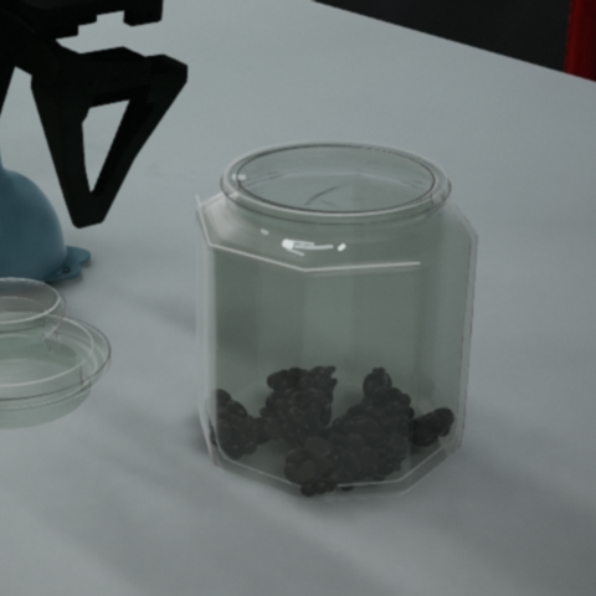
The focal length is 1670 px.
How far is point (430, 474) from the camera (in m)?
0.723
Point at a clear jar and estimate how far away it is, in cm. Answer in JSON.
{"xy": [371, 271], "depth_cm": 65.6}
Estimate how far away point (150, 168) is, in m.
1.089
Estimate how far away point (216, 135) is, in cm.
115.0
